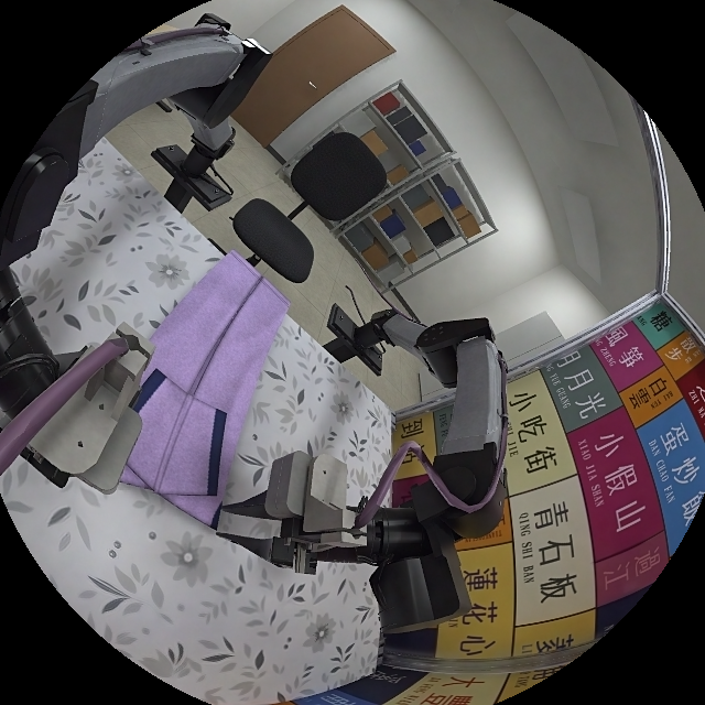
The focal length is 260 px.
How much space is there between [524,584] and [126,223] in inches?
37.98

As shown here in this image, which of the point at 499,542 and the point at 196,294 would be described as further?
the point at 499,542

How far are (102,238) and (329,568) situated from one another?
0.627 metres

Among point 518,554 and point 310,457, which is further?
point 518,554

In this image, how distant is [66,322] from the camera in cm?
17.1

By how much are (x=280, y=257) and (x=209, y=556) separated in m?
1.073

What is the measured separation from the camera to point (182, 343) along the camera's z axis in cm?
30.1

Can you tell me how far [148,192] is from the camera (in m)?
0.314

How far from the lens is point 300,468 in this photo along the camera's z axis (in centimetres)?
14.6

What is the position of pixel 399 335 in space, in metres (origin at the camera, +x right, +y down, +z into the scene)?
(0.096, -0.035, 0.529)

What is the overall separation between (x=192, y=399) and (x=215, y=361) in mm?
71

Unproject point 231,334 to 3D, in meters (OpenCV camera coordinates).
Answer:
(-0.188, -0.028, 0.378)

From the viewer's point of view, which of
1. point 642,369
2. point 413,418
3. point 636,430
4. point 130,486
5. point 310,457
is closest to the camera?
point 310,457

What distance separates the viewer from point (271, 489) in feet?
0.457

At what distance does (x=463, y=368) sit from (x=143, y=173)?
2.006 metres

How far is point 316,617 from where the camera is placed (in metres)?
0.255

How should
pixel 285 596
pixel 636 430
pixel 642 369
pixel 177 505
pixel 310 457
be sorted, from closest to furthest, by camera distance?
pixel 310 457
pixel 177 505
pixel 285 596
pixel 636 430
pixel 642 369

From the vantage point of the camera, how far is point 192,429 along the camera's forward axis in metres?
0.264

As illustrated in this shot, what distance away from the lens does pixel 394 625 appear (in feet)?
0.367

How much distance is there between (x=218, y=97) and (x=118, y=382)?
0.920ft

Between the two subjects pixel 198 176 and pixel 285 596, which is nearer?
pixel 285 596

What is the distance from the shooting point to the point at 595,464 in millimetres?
343

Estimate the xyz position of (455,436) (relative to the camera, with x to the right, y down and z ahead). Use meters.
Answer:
(0.100, 0.082, 0.232)
